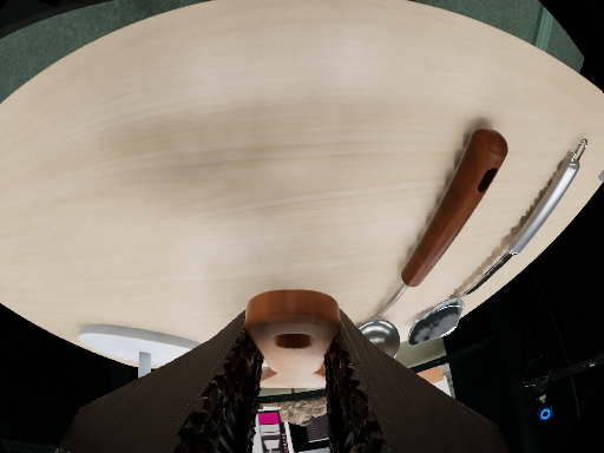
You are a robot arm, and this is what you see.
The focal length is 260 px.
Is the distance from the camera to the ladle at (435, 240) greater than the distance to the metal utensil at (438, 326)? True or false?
False.

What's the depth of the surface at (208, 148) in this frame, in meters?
Estimated at 0.084 meters.

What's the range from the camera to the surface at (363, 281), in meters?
Somewhere near 0.194 meters.

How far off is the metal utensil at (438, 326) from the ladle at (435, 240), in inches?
Best guess: 11.7 inches.

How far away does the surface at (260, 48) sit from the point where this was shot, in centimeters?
About 6.0 centimeters.

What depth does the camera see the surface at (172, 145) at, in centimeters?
Looks like 8.0 centimeters.

